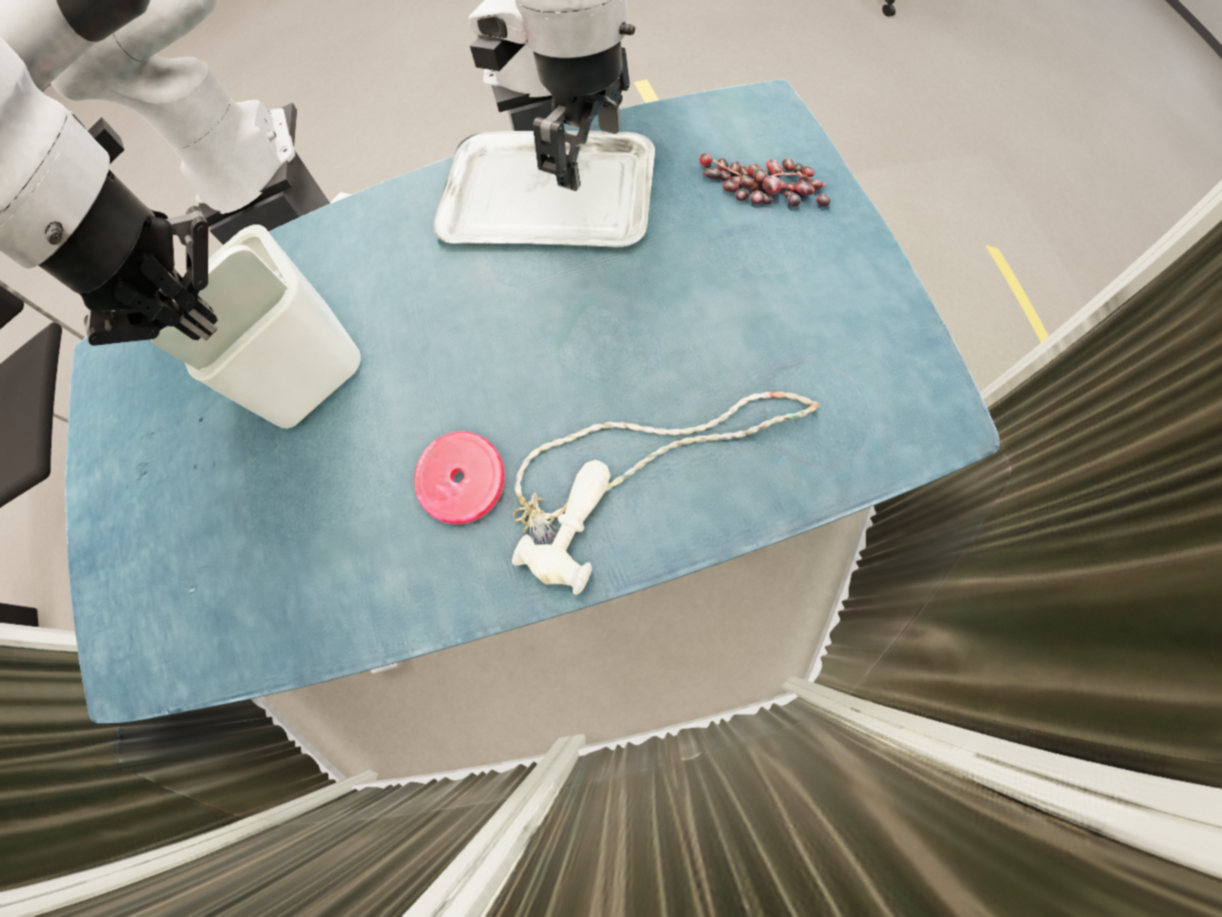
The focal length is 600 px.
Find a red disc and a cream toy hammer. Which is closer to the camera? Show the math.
Red disc: at (446, 463), depth ≈ 59.4 cm
Cream toy hammer: at (549, 566), depth ≈ 53.6 cm
Comparison: 53.6 < 59.4
Closer: cream toy hammer
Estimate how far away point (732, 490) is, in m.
0.584
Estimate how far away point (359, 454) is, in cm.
61.6
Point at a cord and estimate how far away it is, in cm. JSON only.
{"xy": [537, 521], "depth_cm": 57.9}
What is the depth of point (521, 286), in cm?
66.2
